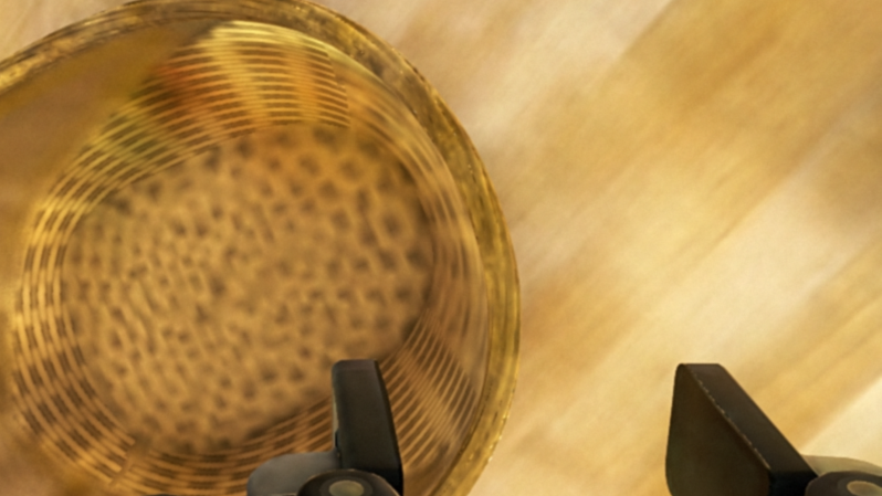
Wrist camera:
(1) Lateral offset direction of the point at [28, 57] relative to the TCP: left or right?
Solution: Left, I think.
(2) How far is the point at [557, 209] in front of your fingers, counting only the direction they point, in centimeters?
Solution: Roughly 14 centimeters ahead of the tips.
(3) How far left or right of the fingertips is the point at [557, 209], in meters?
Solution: Probably 0.04 meters to the right.
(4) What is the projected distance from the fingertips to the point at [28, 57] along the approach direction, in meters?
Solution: The point at [28, 57]: 0.12 meters.
